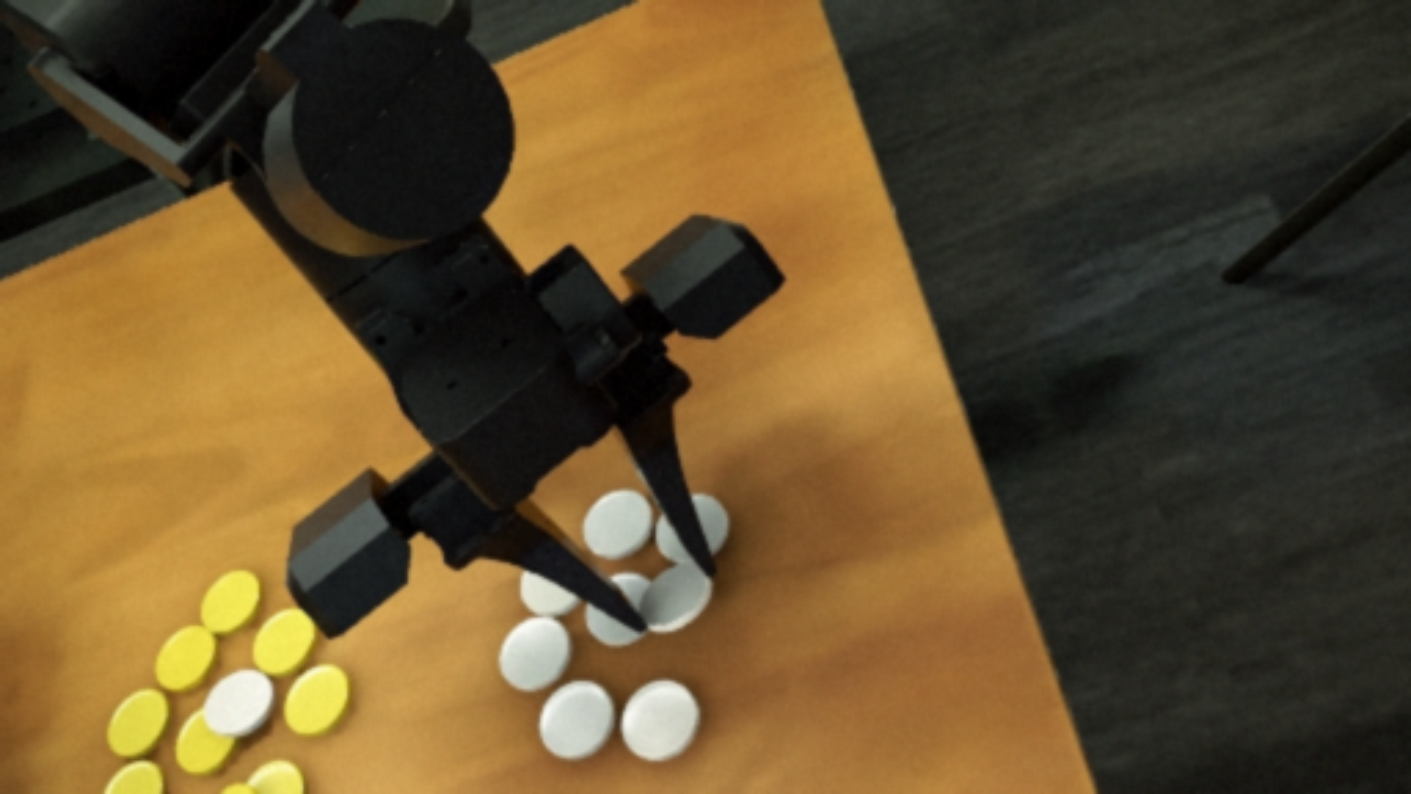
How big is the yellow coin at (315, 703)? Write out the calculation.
Real span ≈ 2.9 cm
Opposite edges: (292, 727), (347, 672)
Span in the image = √((347 - 292)² + (727 - 672)²) = 78 px
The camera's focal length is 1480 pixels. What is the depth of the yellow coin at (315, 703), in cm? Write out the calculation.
Depth = focal length · real span / span in the image = 1480 · 2.9 / 78 = 55.0 cm
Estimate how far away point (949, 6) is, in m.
1.745
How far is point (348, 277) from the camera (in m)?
0.453
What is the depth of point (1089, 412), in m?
1.389
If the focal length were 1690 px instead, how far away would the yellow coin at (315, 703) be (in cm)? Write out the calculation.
Depth = focal length · real span / span in the image = 1690 · 2.9 / 78 = 62.8 cm
